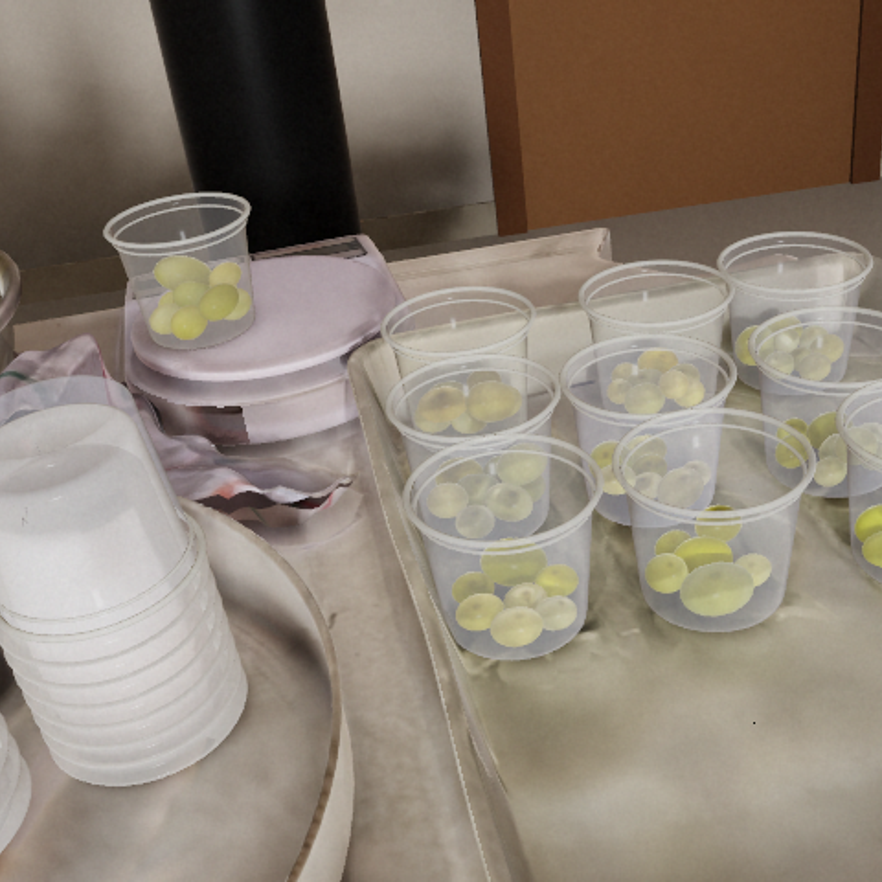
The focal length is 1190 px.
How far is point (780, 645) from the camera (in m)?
0.447
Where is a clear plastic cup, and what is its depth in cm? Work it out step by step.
Location: (201, 282)
Edge pixels: (127, 274), (249, 267)
Span in pixels = sqrt((249 - 127)^2 + (274 - 267)^2) = 122 px
Actual span ≈ 6.2 cm
Depth = focal length * actual span / span in pixels = 1190 * 6.2 / 122 = 60.5 cm
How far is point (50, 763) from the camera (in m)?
0.432
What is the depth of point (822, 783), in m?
0.389
